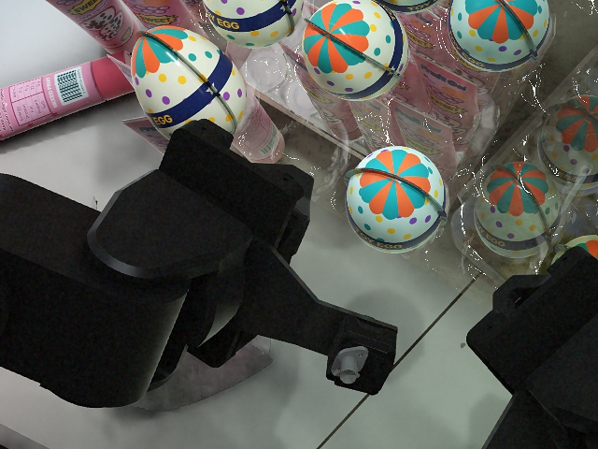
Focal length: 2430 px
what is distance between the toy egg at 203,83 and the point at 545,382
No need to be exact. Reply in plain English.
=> The toy egg at 203,83 and the point at 545,382 are 24 centimetres apart.
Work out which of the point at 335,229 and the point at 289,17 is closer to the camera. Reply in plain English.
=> Of the point at 335,229 and the point at 289,17, the shallower in depth is the point at 289,17.
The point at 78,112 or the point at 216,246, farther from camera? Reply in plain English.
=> Between the point at 78,112 and the point at 216,246, the object deeper in the scene is the point at 78,112.
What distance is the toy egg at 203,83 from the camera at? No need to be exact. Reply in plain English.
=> The estimated depth of the toy egg at 203,83 from the camera is 116 centimetres.
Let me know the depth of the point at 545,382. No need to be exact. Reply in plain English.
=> The distance between the lens and the point at 545,382 is 104 centimetres.
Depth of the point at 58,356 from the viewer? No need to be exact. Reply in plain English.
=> The point at 58,356 is at a depth of 103 centimetres.
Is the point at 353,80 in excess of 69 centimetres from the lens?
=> Yes
